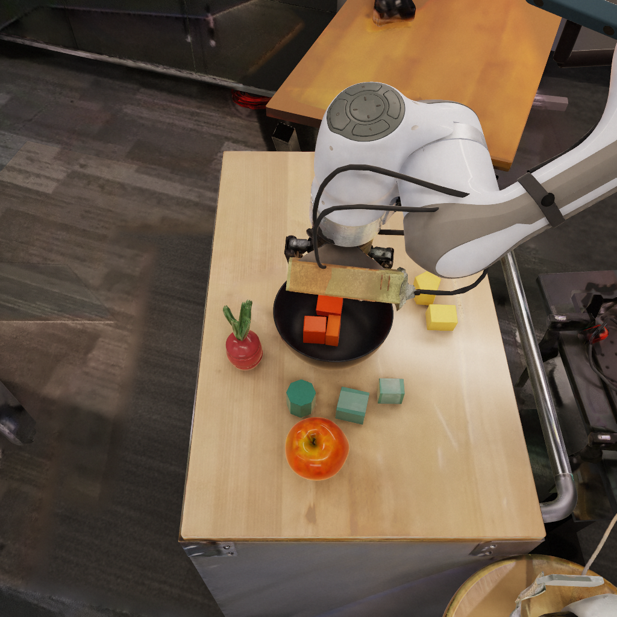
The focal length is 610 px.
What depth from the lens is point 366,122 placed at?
0.54 metres

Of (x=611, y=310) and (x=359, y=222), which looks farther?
(x=611, y=310)

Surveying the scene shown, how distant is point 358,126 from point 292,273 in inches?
7.63

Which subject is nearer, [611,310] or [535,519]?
[535,519]

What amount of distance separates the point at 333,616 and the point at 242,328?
0.74 m

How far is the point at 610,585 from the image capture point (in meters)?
0.79

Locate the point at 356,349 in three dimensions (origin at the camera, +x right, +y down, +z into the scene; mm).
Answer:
(71, 60, 894)

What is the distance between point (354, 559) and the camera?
84.0cm

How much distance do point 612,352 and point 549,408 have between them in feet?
0.86

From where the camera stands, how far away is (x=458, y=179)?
1.833 ft

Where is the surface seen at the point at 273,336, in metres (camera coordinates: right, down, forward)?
(-0.053, 0.042, 0.910)

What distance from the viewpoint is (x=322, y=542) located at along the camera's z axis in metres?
0.77

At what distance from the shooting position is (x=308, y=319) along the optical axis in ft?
2.90

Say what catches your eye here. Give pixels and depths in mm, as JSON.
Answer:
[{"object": "orange red apple", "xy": [315, 454], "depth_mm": 720}, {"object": "red radish", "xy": [243, 349], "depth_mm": 836}, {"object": "yellow block", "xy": [436, 318], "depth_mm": 894}, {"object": "red block", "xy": [313, 335], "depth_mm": 882}, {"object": "green block", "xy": [354, 406], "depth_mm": 815}]

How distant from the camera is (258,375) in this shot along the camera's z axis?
2.861 feet

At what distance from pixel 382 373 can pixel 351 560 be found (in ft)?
0.87

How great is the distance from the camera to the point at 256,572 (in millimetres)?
901

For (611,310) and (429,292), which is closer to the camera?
(429,292)
